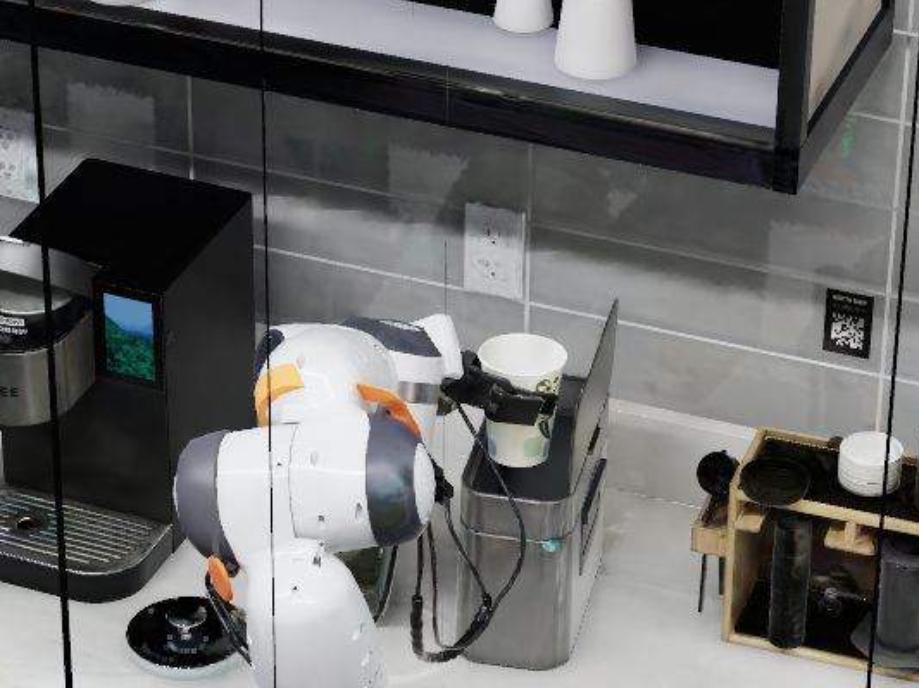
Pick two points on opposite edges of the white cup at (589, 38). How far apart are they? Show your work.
Actual size ≈ 7.4 cm
Edges: (557, 38), (634, 38)
Size in pixels = 634 - 557 = 77 px
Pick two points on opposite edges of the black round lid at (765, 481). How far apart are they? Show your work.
Actual size ≈ 7.3 cm
Edges: (740, 481), (809, 481)
Size in pixels = 809 - 740 = 69 px
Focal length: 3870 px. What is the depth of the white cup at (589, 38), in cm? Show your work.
Depth = focal length * actual size / size in pixels = 3870 * 7.4 / 77 = 371.9 cm
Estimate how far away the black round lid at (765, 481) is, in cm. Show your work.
Depth = focal length * actual size / size in pixels = 3870 * 7.3 / 69 = 409.4 cm
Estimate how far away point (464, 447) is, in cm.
432.5
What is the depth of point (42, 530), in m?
4.119
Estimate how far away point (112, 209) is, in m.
4.130
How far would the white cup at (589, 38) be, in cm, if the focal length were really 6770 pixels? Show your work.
Depth = focal length * actual size / size in pixels = 6770 * 7.4 / 77 = 650.6 cm
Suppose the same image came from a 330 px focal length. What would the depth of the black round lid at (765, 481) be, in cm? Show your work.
Depth = focal length * actual size / size in pixels = 330 * 7.3 / 69 = 34.9 cm
